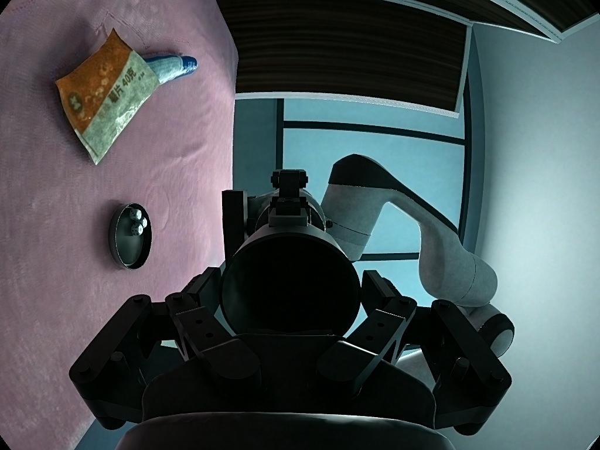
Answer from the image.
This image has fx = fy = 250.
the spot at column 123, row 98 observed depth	19.0 cm
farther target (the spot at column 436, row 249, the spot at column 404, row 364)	The spot at column 404, row 364
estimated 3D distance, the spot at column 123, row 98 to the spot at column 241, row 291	22.4 cm
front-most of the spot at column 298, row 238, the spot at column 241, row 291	The spot at column 241, row 291
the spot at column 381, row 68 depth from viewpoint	90.2 cm
